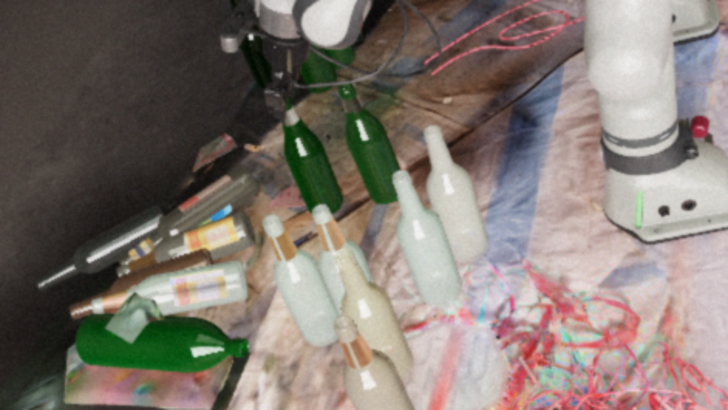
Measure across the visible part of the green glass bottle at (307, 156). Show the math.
Actual size ~ 7.1 cm
Opposite edges: (287, 165), (324, 150)
Size in pixels = sqrt((324 - 287)**2 + (165 - 150)**2) = 40 px
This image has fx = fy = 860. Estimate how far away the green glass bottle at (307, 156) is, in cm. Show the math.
Depth = focal length * actual size / size in pixels = 860 * 7.1 / 40 = 152.7 cm
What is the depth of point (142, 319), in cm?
139.9
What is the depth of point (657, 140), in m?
1.258
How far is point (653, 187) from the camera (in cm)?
130.0
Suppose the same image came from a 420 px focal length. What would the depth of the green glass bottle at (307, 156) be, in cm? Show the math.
Depth = focal length * actual size / size in pixels = 420 * 7.1 / 40 = 74.5 cm
